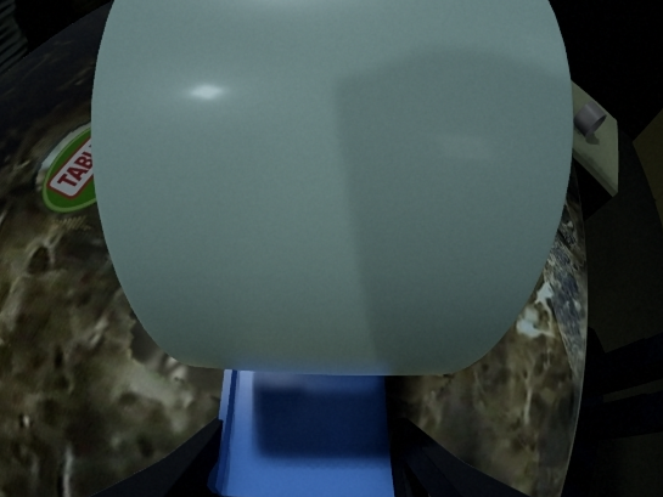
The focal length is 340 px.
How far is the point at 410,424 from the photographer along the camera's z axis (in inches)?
3.49

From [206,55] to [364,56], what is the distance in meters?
0.013

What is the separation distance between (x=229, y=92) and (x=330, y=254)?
0.056 feet

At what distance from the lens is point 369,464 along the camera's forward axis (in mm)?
86

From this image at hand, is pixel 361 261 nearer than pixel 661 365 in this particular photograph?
Yes

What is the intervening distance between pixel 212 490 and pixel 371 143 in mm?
94

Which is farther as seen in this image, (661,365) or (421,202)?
(661,365)

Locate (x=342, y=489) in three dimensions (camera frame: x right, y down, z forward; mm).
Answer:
(4, 69, 79)

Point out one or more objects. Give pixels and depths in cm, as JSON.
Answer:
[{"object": "tape roll", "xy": [358, 116], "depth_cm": 2.6}]

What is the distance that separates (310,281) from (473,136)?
2.0cm

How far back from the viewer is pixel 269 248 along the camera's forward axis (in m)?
0.031

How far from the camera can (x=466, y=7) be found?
0.082 feet

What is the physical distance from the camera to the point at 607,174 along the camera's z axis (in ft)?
1.874

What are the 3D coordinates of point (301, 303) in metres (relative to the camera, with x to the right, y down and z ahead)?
(-0.003, 0.006, 0.034)

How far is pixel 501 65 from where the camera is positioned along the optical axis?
26 millimetres

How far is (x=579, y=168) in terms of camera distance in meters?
0.592

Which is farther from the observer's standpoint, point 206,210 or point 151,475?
point 151,475

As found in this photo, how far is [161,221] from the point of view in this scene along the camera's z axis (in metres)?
0.029
